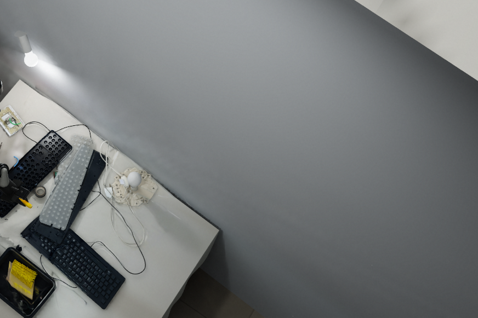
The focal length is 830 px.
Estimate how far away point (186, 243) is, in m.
3.483
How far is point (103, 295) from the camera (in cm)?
335.1
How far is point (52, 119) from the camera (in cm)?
367.2
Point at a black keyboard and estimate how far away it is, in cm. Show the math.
Position in the image: (98, 288)
Opposite edges: (61, 272), (87, 243)
Span in pixels = sqrt((87 - 61)^2 + (272 - 243)^2) = 39 px
Real span: about 15.8 cm
Distance = focal length * real span / span in pixels = 830 * 15.8 / 39 = 336.3 cm
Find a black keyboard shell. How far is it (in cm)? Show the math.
Position in the image: (30, 165)
Opposite edges: (29, 150), (50, 172)
Span in pixels = sqrt((50 - 29)^2 + (172 - 150)^2) = 30 px
Real span: about 13.5 cm
Distance = focal length * real span / span in pixels = 830 * 13.5 / 30 = 373.5 cm
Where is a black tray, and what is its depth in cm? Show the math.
Position in the image: (42, 294)
Opposite edges: (4, 301), (34, 264)
Span in pixels = sqrt((34 - 4)^2 + (301 - 264)^2) = 48 px
Real span: about 18.6 cm
Distance = focal length * real span / span in pixels = 830 * 18.6 / 48 = 321.6 cm
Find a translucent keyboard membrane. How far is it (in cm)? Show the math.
Position in the image: (60, 191)
Opposite edges: (52, 223), (84, 135)
Span in pixels = sqrt((84 - 52)^2 + (223 - 135)^2) = 94 px
Real span: about 41.7 cm
Distance = focal length * real span / span in pixels = 830 * 41.7 / 94 = 368.2 cm
